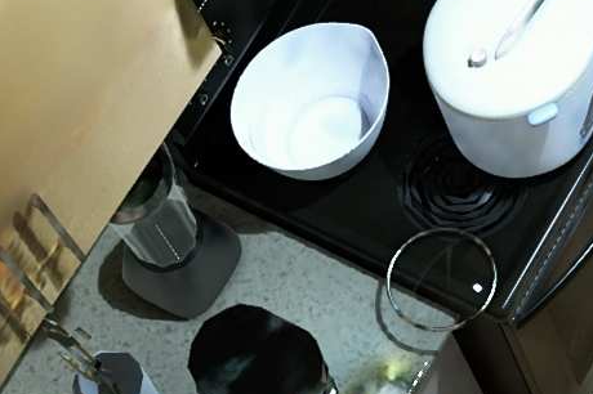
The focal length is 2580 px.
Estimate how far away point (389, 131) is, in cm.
420.9
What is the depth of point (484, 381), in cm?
445.9
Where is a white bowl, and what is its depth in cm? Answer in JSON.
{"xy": [281, 101], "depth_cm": 423.7}
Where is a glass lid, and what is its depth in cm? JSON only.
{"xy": [442, 286], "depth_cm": 402.3}
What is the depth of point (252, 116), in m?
4.190
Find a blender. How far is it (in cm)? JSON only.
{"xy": [196, 291], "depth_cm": 415.9}
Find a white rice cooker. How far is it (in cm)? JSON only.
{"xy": [509, 30], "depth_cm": 389.8}
